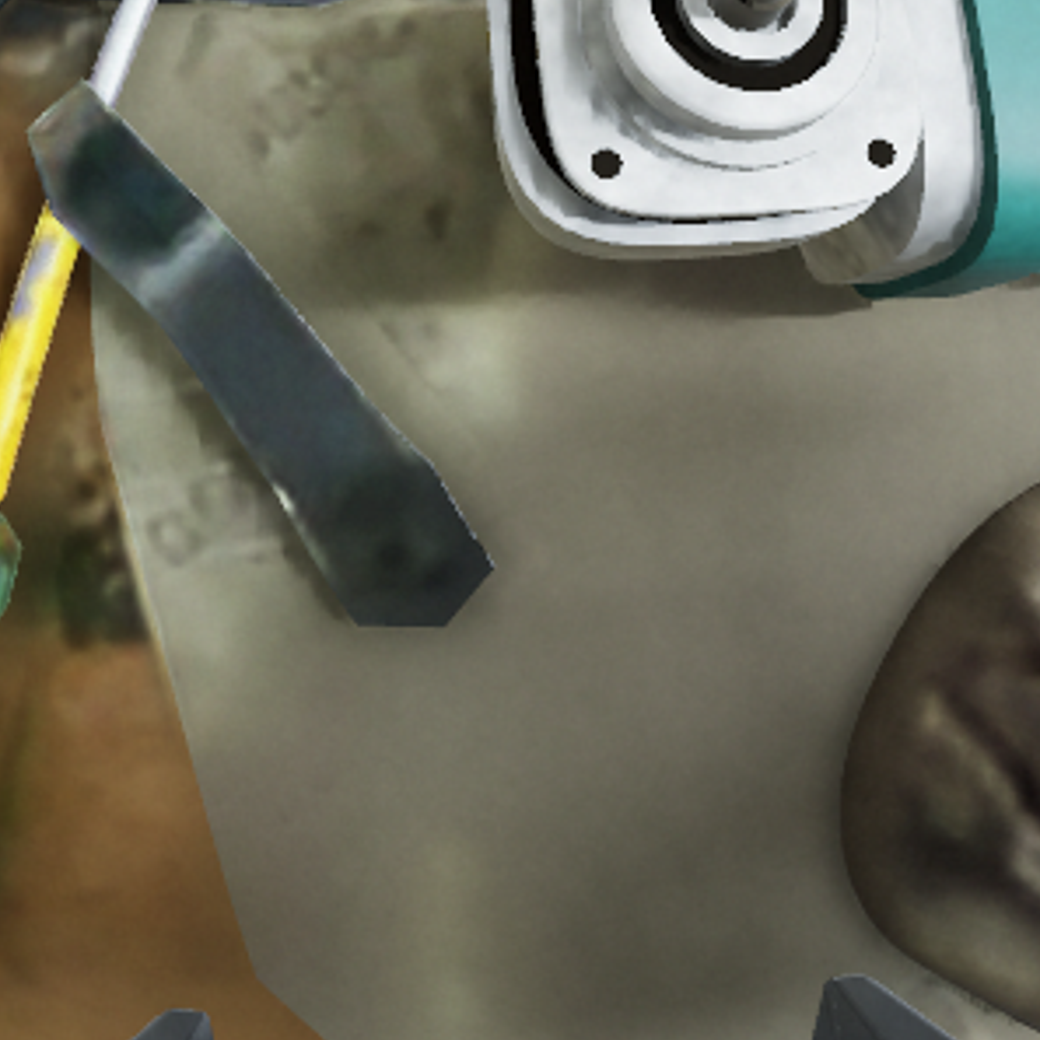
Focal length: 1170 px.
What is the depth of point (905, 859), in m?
0.223
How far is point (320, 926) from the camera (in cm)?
23.4
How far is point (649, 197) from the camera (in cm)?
15.9
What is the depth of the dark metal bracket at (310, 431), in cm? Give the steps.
Real span ≈ 12.9 cm
Endpoints: (63, 98), (449, 619)
Apparent span = √((449 − 63)² + (619 − 98)²) = 648 px
Depth = focal length × real span ÷ apparent span = 1170 × 12.9 ÷ 648 = 23.3 cm
